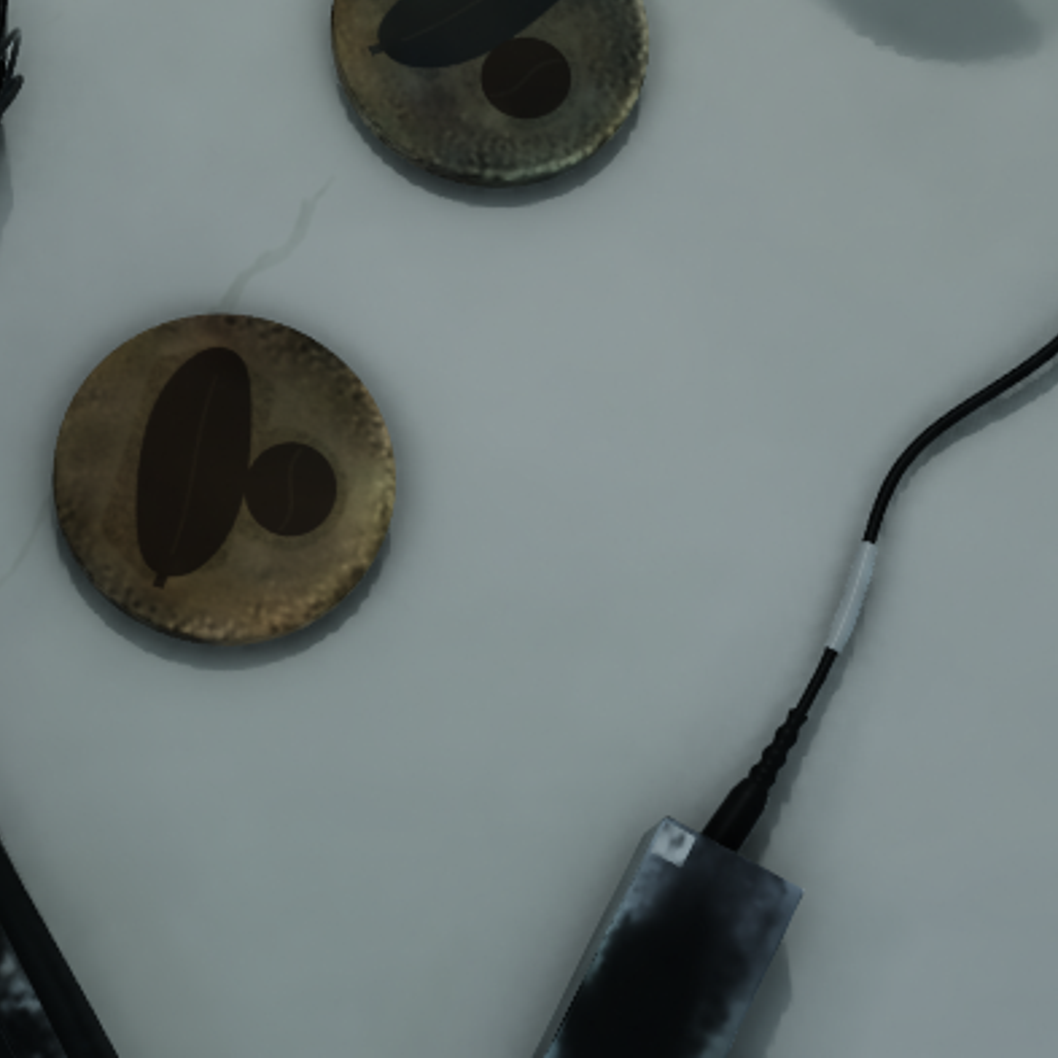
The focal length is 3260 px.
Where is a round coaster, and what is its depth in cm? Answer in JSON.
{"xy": [520, 28], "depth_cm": 102.8}
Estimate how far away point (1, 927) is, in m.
0.900
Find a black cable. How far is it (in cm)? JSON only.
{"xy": [868, 542], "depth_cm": 101.1}
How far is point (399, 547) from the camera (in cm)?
98.2
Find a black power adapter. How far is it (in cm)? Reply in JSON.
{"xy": [658, 957], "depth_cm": 93.4}
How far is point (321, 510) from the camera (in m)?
0.968
